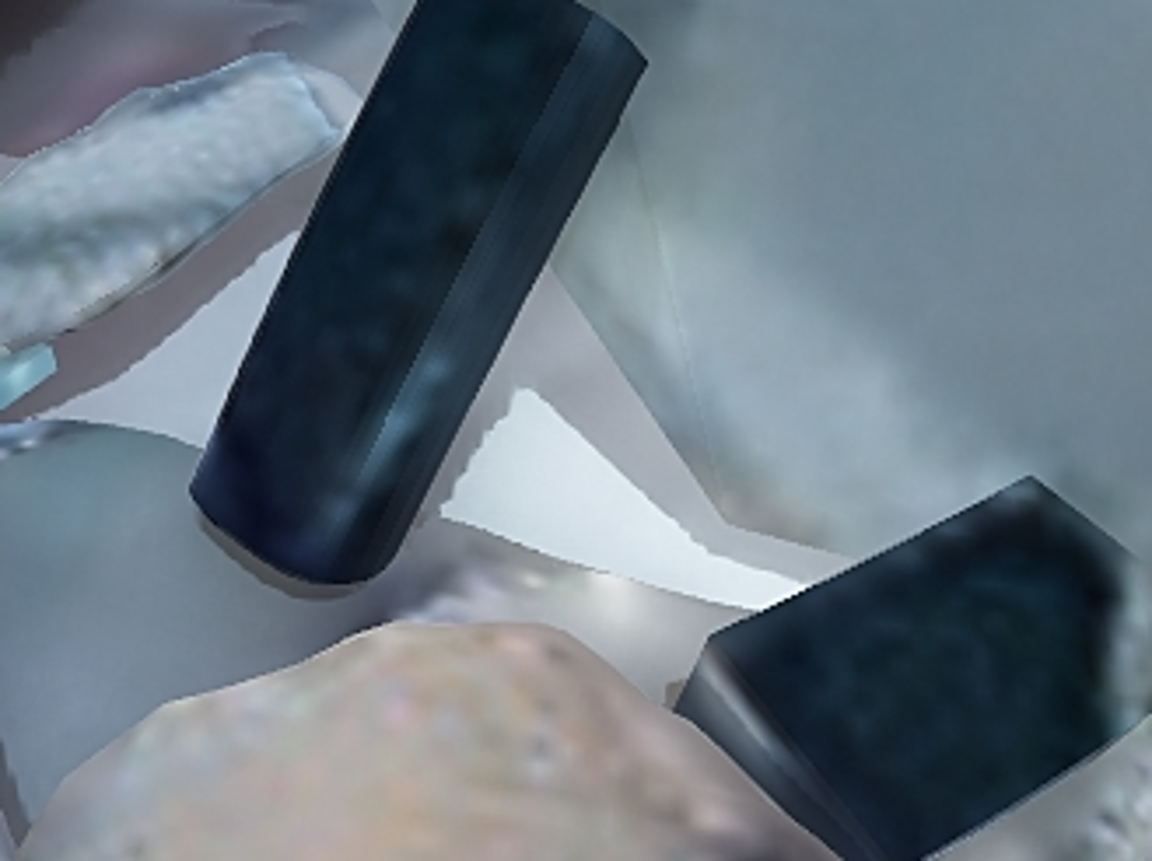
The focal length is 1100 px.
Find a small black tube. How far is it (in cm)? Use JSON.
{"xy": [393, 260], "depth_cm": 8.5}
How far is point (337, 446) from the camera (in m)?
0.09
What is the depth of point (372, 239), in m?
0.09
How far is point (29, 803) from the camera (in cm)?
6.8
